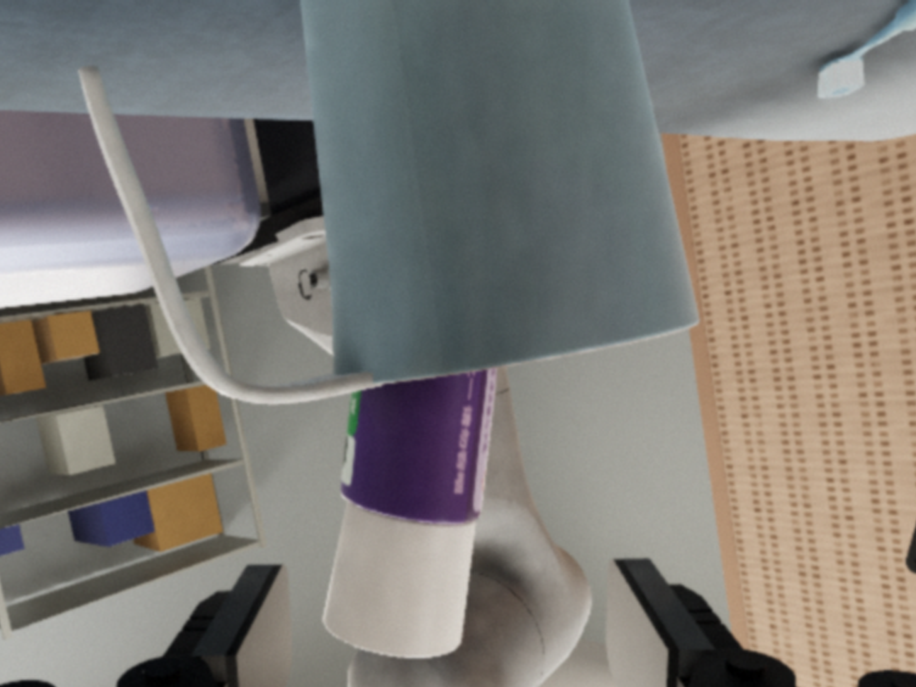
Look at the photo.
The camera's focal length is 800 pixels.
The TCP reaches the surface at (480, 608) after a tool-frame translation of 32 mm right, 186 mm down and 396 mm forward.
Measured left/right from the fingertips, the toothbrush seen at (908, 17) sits 185 mm right.
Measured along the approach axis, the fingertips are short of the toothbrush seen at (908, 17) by 208 mm.
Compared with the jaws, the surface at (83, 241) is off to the left.
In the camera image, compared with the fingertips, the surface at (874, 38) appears higher.
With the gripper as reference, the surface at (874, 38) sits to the right.
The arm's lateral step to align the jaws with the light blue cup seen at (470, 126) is 4 mm right.
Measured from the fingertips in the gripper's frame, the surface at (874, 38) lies 189 mm right, 157 mm up and 241 mm forward.
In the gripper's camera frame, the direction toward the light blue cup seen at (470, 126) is up.
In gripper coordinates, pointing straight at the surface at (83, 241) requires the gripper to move up.
